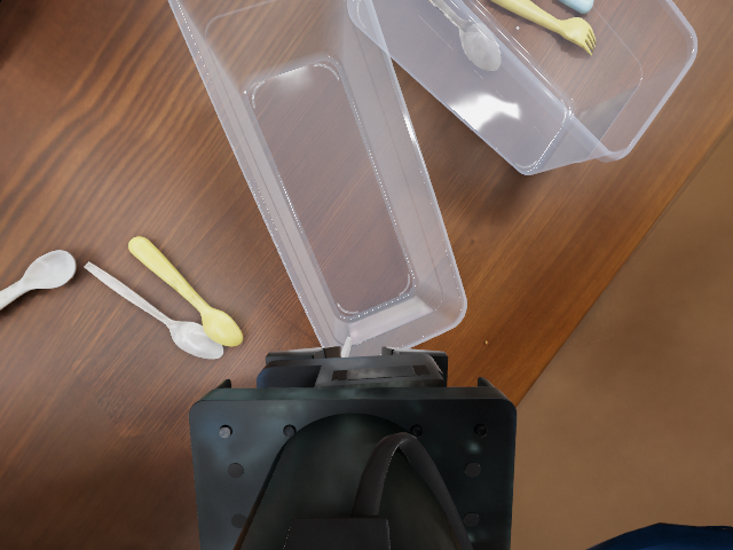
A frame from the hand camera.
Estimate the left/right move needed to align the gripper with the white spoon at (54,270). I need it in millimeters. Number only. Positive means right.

-327

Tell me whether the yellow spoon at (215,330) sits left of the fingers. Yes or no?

yes

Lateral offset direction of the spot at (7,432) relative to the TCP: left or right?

left

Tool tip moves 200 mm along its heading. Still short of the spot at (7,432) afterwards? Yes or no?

no

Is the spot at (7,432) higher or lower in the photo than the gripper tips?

lower

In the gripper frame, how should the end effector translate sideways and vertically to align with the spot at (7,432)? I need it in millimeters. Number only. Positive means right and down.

(-402, 126)

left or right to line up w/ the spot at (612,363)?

right

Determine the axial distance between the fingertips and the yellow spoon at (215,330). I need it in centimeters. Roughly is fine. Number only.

9

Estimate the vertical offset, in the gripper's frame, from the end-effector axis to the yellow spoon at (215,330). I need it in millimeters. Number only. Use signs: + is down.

11

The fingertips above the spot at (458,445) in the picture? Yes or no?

yes

